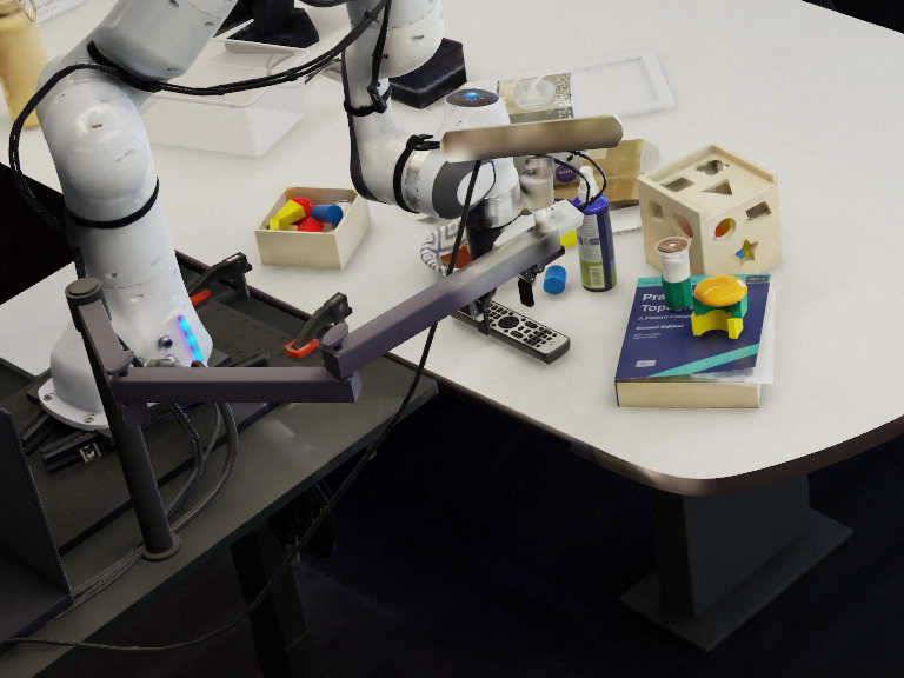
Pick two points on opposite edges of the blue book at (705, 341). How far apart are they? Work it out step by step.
True size ~ 19.7 cm
Edge pixels: (622, 341), (774, 341)
Apparent size = 774 - 622 = 152 px
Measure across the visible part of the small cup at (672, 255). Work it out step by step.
True size ~ 6.1 cm
Edge pixels: (672, 236), (672, 282)
Apparent size = 282 - 236 = 46 px
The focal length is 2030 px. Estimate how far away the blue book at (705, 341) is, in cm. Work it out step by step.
Distance = focal length * true size / apparent size = 2030 * 19.7 / 152 = 263.1 cm
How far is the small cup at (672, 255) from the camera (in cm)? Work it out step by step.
Distance = focal length * true size / apparent size = 2030 * 6.1 / 46 = 269.2 cm
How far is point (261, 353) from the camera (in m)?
2.53
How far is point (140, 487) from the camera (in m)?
2.22
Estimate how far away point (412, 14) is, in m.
2.37
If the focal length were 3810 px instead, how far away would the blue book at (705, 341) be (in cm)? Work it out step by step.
Distance = focal length * true size / apparent size = 3810 * 19.7 / 152 = 493.8 cm
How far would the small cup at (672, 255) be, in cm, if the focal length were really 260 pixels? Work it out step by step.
Distance = focal length * true size / apparent size = 260 * 6.1 / 46 = 34.5 cm
